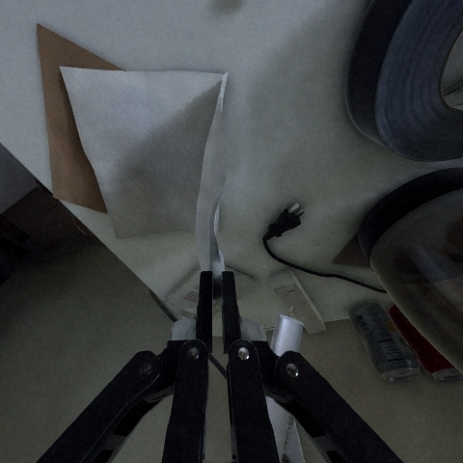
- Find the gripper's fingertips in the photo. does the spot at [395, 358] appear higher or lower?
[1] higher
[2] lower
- 2
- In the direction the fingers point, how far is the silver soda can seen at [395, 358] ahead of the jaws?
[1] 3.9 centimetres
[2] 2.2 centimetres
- 1
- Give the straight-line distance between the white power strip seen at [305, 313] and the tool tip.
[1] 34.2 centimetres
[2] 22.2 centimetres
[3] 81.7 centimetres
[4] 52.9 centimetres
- 1
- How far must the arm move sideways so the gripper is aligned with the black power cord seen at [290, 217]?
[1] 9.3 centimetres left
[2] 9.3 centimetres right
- 2
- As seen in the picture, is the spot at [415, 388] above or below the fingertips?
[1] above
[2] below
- 2
